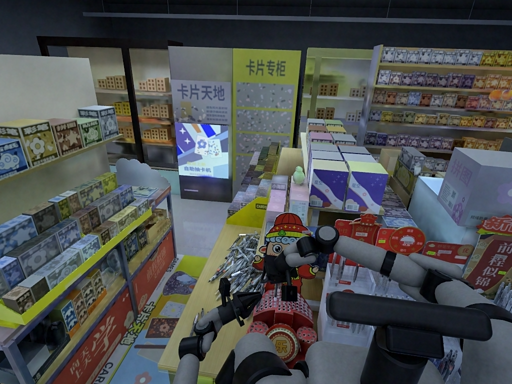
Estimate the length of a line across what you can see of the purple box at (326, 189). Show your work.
Real size ≈ 20.3 cm
Endpoints: (325, 207), (330, 160)
Apparent size = √((330 − 325)² + (207 − 160)²) = 47 px
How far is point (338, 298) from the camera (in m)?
0.326
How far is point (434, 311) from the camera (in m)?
0.314
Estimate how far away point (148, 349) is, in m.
1.823
